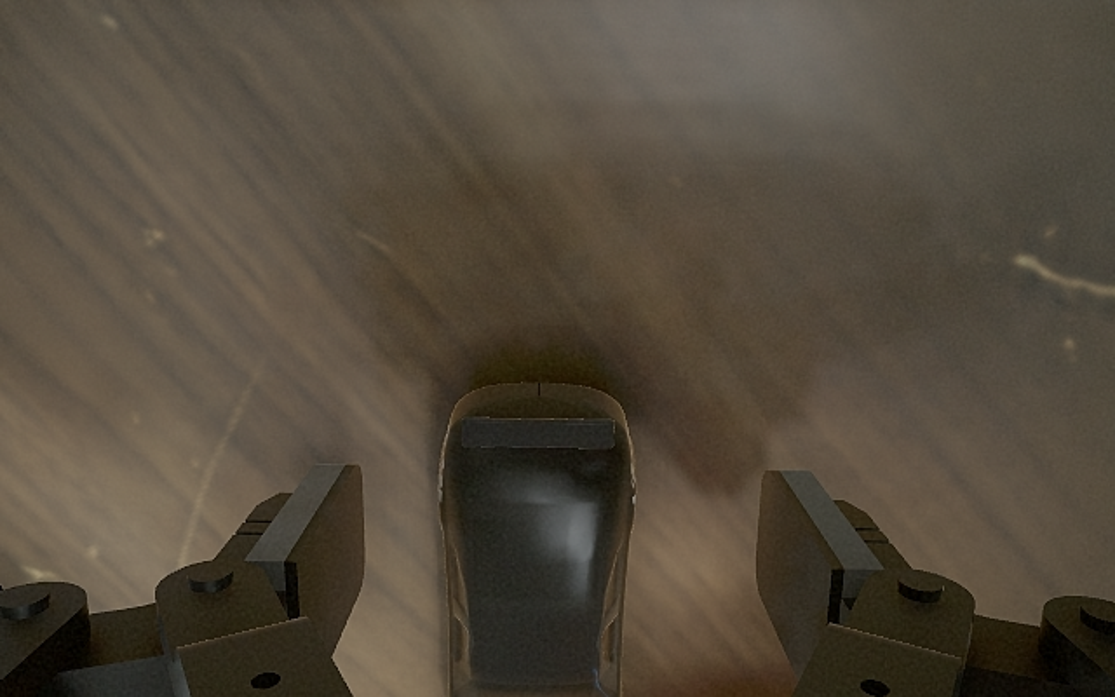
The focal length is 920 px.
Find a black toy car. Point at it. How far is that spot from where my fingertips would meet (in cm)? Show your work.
Where the fingertips would meet: pixel (561, 522), depth ≈ 15.2 cm
Black toy car: pixel (504, 520), depth ≈ 14.9 cm
Forward = object depth − fingertip depth = 14.9 − 15.2 = -0.3 cm
Right of the fingertips ≈ -0.9 cm
Down from the fingertips ≈ -0.1 cm
Total distance = √(forward² + right² + down²) = √((-0.3)² + (-0.9)² + (-0.1)²) = 1.0 cm
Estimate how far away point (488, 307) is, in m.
0.158
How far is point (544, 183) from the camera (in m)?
0.150
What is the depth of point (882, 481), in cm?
17.1
